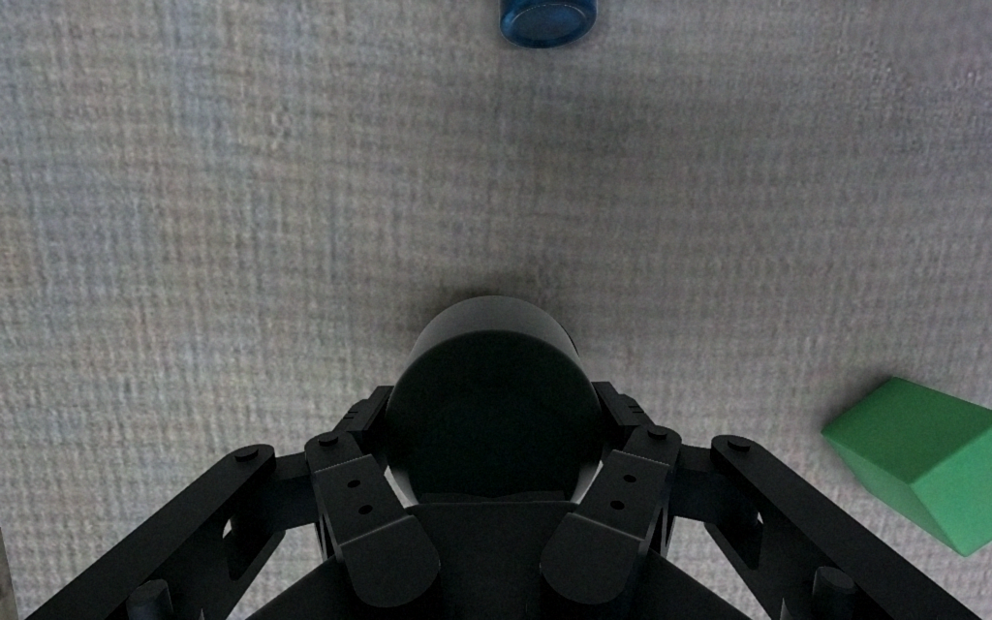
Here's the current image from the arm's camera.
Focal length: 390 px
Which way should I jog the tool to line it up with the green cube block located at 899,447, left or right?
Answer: right
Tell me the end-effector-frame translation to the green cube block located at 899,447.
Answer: 196 millimeters to the right, then 36 millimeters down, then 30 millimeters forward
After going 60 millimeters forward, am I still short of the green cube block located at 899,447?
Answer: no
